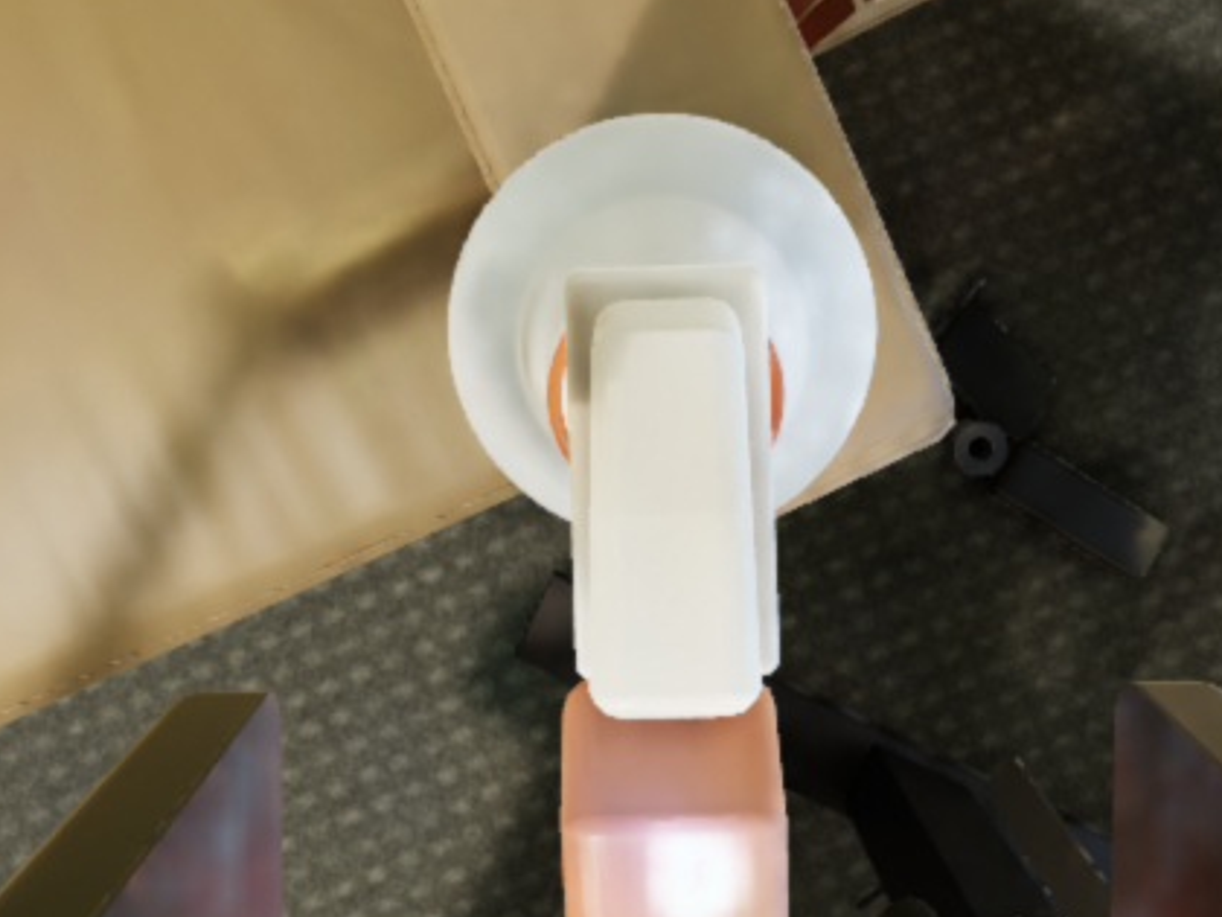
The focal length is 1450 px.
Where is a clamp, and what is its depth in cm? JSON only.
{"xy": [1019, 473], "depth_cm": 112.5}
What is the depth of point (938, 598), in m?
1.153
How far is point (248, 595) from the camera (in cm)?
68.8
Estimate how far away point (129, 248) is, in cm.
65.7
